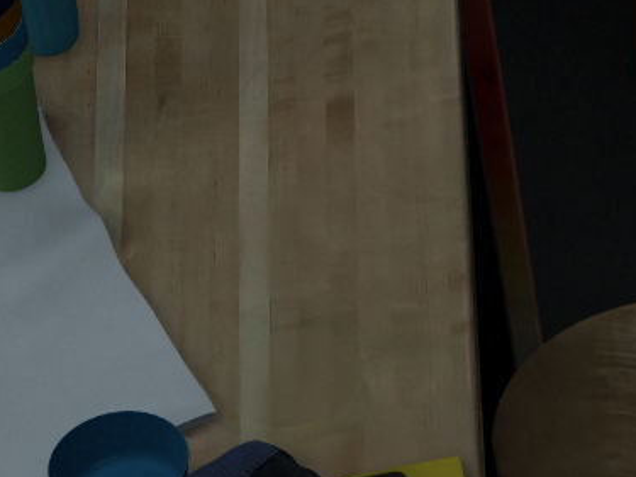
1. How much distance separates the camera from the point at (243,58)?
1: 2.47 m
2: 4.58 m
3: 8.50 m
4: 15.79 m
2
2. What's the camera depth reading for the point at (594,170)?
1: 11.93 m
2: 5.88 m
2
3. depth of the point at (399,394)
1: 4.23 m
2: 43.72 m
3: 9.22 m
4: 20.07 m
1
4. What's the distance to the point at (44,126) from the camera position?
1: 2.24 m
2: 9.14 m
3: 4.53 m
3
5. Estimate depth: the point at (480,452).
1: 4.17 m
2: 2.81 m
1
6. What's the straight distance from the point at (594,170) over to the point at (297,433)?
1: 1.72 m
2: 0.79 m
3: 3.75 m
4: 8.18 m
1
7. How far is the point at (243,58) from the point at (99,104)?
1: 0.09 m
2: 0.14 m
2
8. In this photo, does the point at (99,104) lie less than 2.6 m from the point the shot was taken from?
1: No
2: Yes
1
